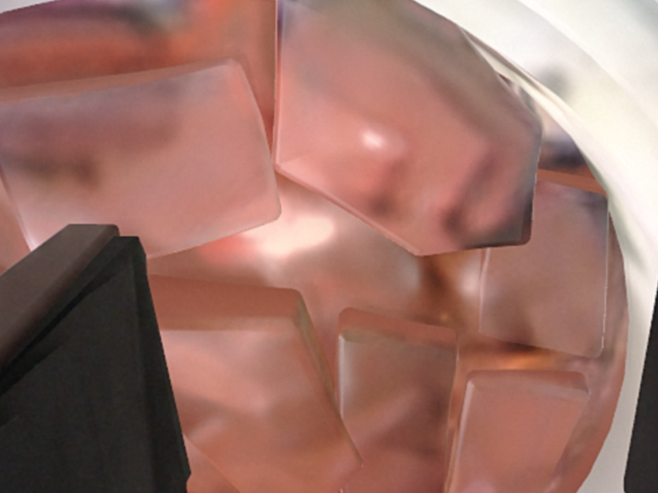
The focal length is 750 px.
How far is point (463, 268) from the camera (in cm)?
12.1
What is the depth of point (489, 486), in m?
0.138
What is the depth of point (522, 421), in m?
0.131
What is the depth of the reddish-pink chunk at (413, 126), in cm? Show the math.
True size ≈ 4.0 cm
Edges: (276, 43), (533, 198)
Size in the image = √((533 − 276)² + (198 − 43)²) = 300 px
Distance from the camera = focal length × true size ÷ size in the image = 750 × 4.0 ÷ 300 = 10.0 cm
